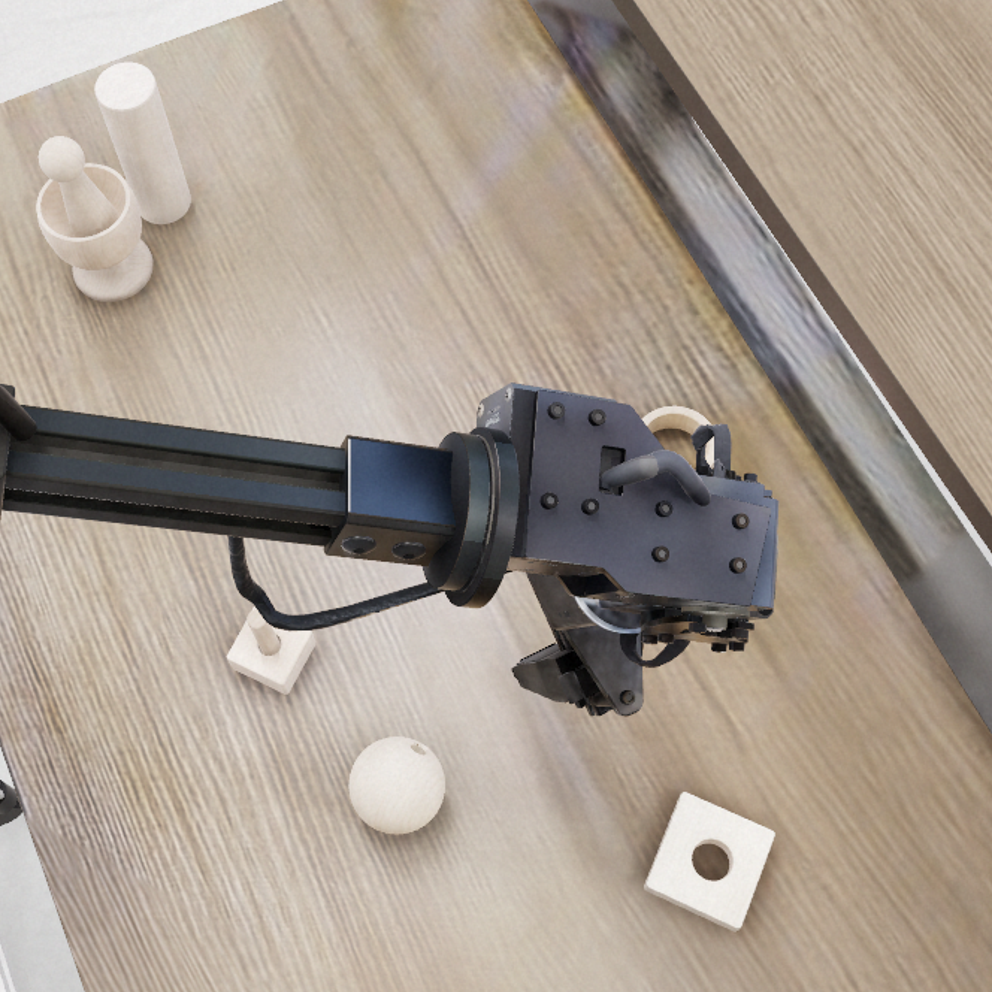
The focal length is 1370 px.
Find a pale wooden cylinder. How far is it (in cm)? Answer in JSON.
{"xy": [153, 186], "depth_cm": 69.4}
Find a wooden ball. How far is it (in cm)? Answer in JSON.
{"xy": [413, 794], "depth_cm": 56.6}
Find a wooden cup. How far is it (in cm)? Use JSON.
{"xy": [108, 266], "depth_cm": 67.6}
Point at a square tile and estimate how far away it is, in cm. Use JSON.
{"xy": [740, 882], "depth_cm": 57.6}
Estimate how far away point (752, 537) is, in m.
0.375
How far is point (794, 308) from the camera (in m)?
0.695
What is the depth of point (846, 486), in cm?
65.7
